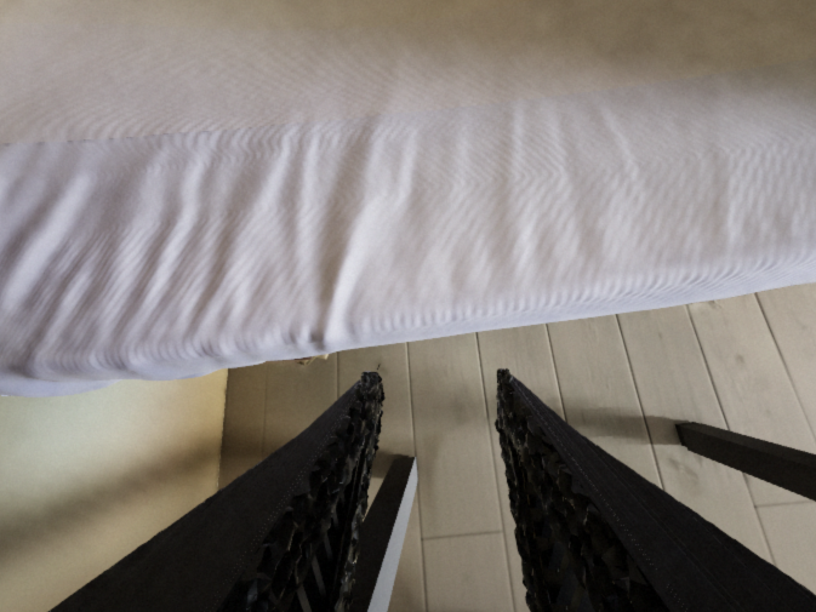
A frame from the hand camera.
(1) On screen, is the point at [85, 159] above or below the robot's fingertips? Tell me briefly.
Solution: The point at [85, 159] appears above the robot's fingertips in the photo.
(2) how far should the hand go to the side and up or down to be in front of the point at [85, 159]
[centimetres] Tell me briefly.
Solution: 23.5 cm left and 6.5 cm up.
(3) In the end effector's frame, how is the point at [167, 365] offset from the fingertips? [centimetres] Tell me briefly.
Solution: You'd move 16.4 cm left, 5.0 cm down and 6.8 cm forward.
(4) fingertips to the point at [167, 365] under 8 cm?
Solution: Nope.
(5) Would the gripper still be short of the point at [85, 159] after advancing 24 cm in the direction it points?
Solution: Nope.
